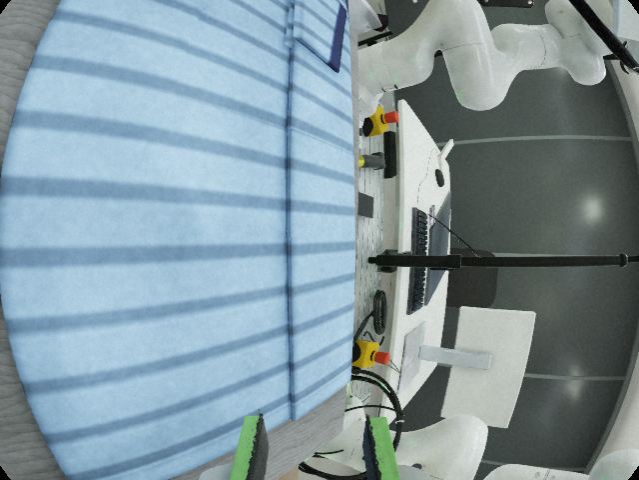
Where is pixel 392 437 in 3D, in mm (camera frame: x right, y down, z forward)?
(145, 391, 421)

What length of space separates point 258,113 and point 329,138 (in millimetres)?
66

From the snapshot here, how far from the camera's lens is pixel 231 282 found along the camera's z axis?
0.439 feet

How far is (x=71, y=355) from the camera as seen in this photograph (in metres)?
0.067

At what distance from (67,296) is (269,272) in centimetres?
10.8

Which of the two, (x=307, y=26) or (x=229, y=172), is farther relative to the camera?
(x=307, y=26)

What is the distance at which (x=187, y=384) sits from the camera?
110mm

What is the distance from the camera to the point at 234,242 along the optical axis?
0.135 m

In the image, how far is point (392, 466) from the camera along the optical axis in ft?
0.222

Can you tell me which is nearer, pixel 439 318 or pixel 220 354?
pixel 220 354

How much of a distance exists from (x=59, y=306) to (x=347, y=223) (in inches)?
7.66

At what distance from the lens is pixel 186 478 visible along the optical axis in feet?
0.334

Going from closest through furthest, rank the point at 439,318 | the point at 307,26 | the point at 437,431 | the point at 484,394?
the point at 307,26 < the point at 437,431 < the point at 484,394 < the point at 439,318

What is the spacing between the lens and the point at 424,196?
992 mm

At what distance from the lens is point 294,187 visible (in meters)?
0.163

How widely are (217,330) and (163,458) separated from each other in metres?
0.082

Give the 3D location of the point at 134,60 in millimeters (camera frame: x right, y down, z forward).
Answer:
(-84, -81, 82)
